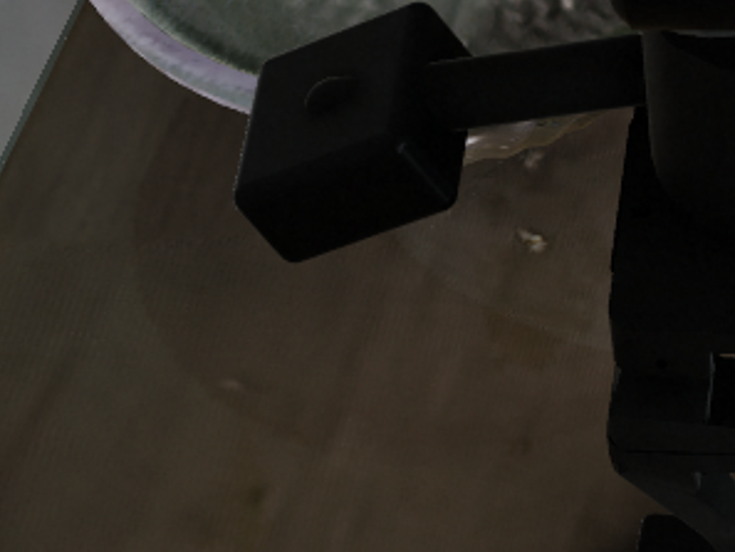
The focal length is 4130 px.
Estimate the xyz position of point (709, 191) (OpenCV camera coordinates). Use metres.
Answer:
(0.065, -0.016, 0.787)

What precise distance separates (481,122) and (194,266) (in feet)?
0.722

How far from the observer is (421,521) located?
0.952m

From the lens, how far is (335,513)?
0.956 metres

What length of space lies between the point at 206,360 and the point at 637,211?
0.702 ft

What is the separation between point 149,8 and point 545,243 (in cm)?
11.3

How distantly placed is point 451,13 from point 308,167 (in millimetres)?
161

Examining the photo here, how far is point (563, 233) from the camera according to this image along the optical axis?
101.0cm

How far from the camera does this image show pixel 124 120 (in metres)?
1.053

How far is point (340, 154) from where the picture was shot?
0.801m

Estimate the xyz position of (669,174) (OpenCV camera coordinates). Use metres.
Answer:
(0.058, -0.019, 0.796)

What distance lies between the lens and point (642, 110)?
81.8 cm

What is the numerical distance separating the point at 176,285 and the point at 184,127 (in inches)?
2.17

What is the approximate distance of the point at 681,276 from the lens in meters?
0.787

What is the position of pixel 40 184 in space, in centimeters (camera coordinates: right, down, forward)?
(-8.2, -2.3, 104.0)

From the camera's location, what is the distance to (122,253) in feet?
3.348

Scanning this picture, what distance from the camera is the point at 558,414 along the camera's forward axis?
0.970 m
